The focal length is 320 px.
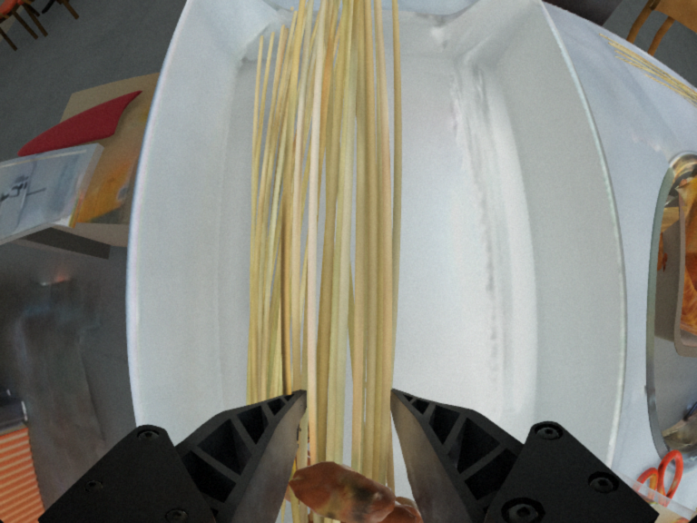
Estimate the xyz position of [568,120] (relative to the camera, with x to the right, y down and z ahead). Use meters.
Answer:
(0.138, -0.089, 0.155)

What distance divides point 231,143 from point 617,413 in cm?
29.6

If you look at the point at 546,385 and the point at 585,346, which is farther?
the point at 546,385

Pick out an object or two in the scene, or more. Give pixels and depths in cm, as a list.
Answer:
- red handled scissors (642, 476): 16.4 cm

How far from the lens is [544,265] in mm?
183

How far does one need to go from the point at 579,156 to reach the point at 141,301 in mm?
254

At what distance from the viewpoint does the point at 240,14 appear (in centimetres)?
17.5

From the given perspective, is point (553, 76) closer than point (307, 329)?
No

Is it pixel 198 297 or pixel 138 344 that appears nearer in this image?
pixel 138 344

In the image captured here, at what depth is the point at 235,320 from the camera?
188 mm

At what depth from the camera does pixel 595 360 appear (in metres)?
0.139

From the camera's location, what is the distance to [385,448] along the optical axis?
94mm

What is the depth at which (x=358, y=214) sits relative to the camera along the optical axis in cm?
10.1

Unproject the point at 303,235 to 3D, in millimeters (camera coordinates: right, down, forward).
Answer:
(-28, -16, 195)

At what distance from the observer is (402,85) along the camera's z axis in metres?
0.210

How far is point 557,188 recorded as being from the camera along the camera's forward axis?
17.0cm

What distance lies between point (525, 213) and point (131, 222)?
9.36 inches

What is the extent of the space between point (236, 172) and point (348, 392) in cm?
15.9
